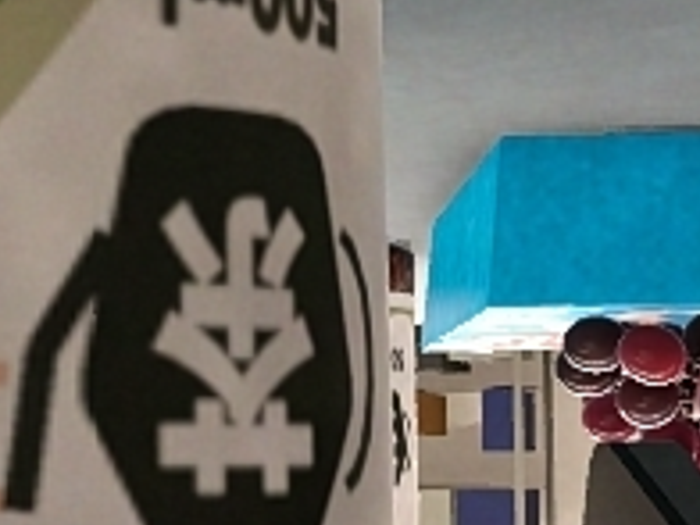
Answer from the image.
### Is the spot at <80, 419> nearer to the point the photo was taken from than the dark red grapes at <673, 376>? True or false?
True

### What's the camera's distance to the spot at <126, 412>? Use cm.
13.4 centimetres

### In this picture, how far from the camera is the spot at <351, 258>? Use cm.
15.3 centimetres

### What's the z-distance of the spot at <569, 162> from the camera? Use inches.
18.0 inches

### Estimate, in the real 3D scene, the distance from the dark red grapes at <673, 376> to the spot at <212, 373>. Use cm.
33.4 centimetres

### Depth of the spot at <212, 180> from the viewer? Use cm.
14.1 centimetres

